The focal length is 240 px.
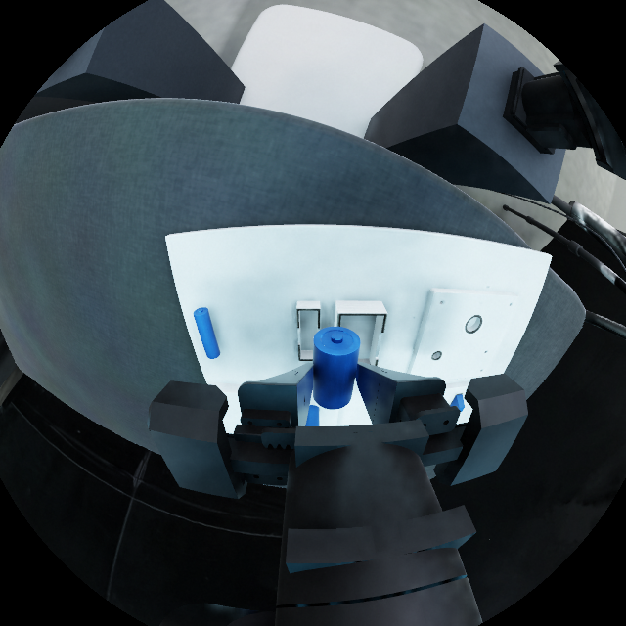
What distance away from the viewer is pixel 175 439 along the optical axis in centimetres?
8.0

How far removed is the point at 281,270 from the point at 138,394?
0.305 meters

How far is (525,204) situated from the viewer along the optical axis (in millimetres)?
770

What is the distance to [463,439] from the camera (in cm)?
9.1

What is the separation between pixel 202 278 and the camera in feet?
0.624

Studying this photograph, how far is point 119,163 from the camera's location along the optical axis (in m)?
0.137

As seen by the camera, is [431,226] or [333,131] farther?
[431,226]

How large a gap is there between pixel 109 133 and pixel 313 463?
284 millimetres

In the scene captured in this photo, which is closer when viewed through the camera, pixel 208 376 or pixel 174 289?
pixel 174 289

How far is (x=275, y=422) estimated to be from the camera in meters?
0.105

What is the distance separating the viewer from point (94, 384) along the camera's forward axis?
291 millimetres

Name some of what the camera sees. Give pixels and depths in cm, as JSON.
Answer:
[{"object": "thick blue cylinder", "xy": [334, 380], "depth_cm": 16.2}, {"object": "thin blue cylinder", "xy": [206, 324], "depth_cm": 20.0}]

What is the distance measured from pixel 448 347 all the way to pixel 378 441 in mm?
184

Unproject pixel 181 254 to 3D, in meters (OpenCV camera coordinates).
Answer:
(-0.110, -0.048, 0.179)

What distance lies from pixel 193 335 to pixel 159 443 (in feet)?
0.502

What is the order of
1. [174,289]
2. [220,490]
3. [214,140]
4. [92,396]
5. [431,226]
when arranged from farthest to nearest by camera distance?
[92,396] > [174,289] > [431,226] > [214,140] > [220,490]

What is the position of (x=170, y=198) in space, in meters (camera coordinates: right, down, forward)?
(-0.116, -0.093, 0.159)

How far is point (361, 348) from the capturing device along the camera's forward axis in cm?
22.8
